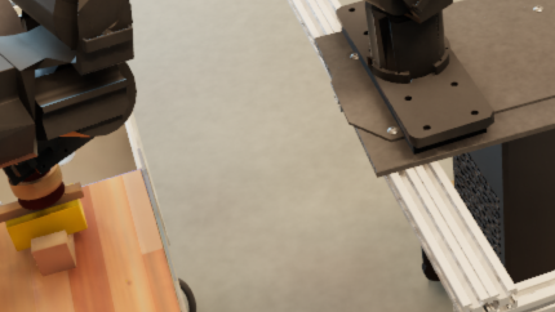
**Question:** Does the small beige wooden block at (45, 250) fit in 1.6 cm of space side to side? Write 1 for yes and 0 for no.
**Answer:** 0

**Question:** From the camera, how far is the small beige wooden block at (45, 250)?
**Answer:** about 85.3 cm

